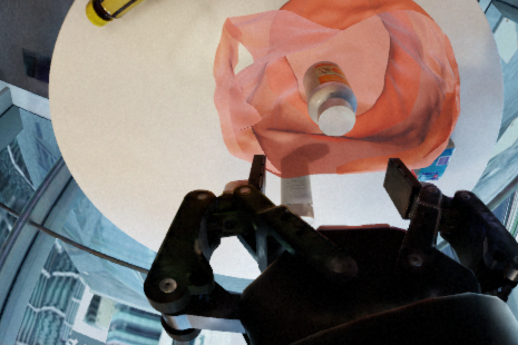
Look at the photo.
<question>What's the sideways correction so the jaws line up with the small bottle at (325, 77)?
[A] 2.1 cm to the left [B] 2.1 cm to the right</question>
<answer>[B] 2.1 cm to the right</answer>
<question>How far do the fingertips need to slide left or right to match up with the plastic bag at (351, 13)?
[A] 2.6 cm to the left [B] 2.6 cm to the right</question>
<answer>[B] 2.6 cm to the right</answer>
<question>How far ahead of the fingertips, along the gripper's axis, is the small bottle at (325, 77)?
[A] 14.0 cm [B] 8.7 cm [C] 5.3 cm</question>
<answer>[A] 14.0 cm</answer>
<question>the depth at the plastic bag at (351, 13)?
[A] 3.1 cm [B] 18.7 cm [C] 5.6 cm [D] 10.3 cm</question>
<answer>[B] 18.7 cm</answer>
